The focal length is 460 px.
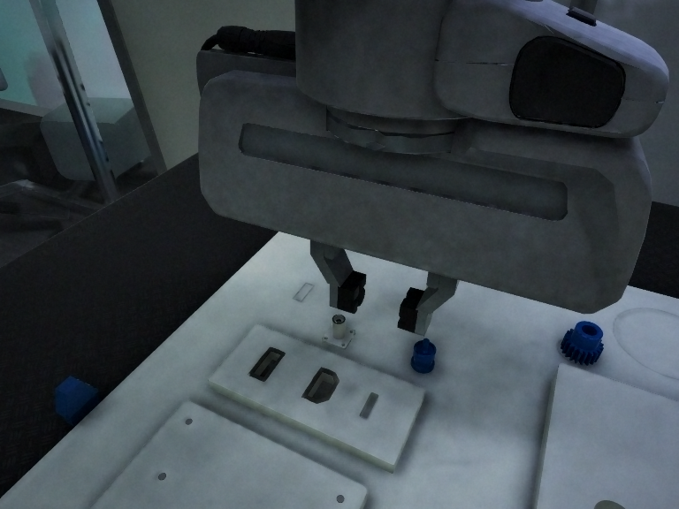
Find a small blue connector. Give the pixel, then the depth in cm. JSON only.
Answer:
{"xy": [423, 355], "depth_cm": 27.3}

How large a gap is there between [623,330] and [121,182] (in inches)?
72.75

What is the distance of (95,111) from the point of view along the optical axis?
1.857m

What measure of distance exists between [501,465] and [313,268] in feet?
0.620

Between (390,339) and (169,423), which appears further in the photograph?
(390,339)

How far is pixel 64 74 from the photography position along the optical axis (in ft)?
4.676

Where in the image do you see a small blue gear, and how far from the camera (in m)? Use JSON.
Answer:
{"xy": [590, 344], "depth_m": 0.278}

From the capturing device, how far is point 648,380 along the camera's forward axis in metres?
0.277

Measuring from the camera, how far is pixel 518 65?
5.42 inches

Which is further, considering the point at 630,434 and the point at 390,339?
the point at 390,339

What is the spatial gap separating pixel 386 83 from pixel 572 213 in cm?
8.3

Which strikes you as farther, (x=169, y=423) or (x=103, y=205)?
(x=103, y=205)

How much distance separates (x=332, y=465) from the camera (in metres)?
0.236

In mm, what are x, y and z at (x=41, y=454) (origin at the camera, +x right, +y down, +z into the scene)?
(-160, 108, 249)

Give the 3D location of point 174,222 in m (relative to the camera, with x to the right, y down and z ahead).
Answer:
(-0.152, -0.030, 0.425)

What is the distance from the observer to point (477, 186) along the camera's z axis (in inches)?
7.14

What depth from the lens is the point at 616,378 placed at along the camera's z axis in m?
0.278

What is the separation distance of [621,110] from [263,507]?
0.211m

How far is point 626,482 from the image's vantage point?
0.707 ft
